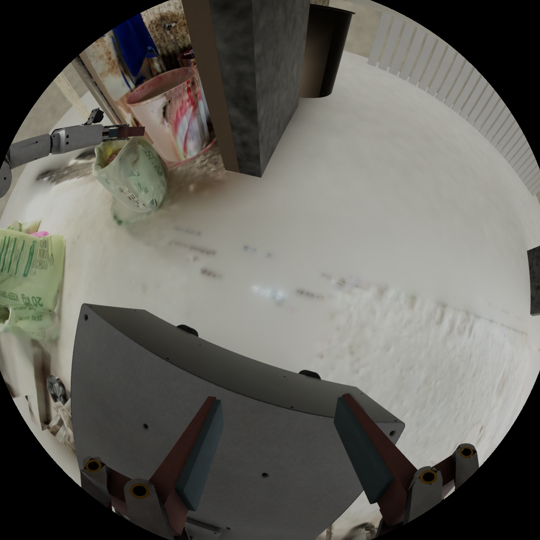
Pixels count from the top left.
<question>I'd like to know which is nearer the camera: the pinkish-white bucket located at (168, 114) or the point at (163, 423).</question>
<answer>The point at (163, 423)</answer>
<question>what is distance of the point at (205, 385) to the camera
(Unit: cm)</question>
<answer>20.6 cm</answer>
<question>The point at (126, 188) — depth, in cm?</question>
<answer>52.1 cm</answer>
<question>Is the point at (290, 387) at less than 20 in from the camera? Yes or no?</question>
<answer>Yes</answer>
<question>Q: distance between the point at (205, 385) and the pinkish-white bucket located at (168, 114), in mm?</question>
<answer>792 mm</answer>
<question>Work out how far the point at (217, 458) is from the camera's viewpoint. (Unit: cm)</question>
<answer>18.0 cm</answer>
